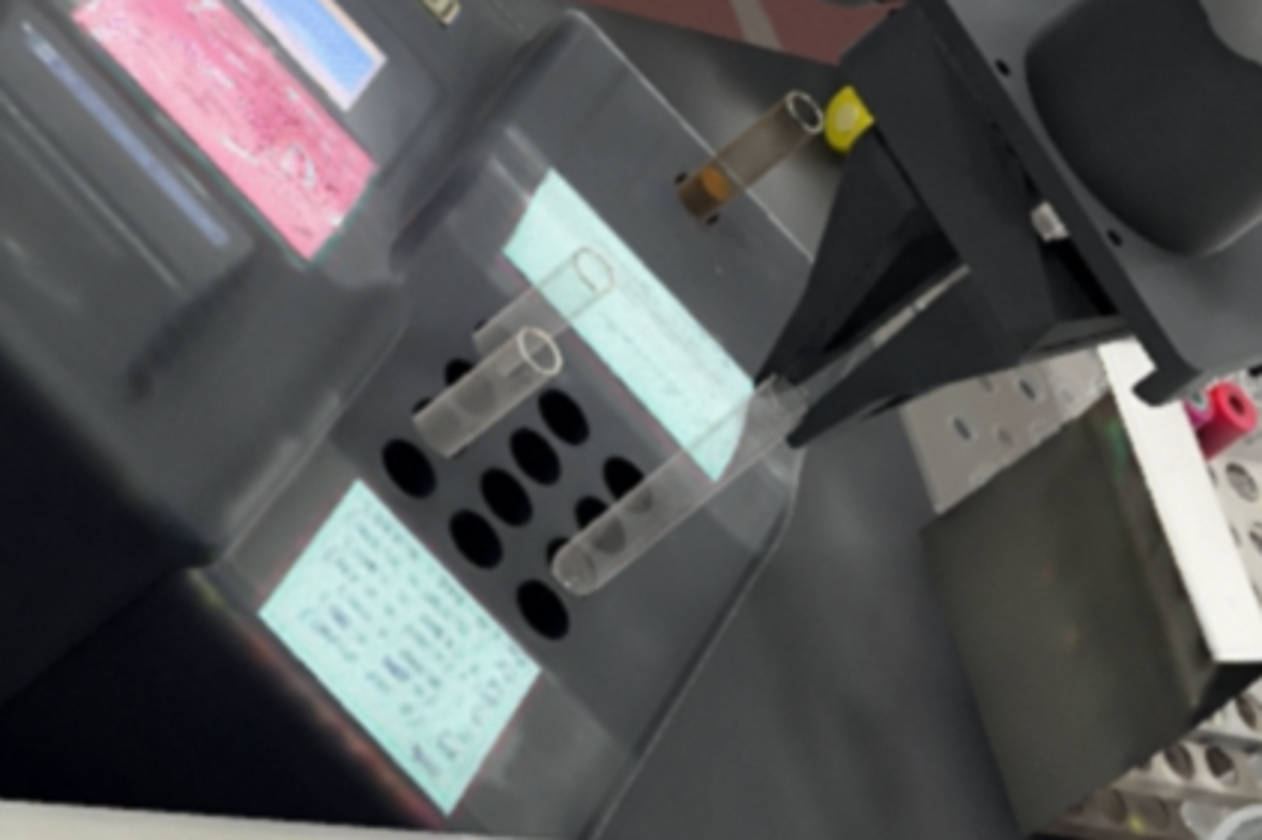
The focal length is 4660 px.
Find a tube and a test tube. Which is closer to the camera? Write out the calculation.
Tube: pixel (659, 506), depth ~ 98.0 cm
Test tube: pixel (734, 165), depth ~ 114.5 cm
Depths: 98.0 < 114.5
Closer to the camera: tube
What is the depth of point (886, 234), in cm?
92.0
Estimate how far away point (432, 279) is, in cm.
102.7
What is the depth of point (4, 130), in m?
0.947
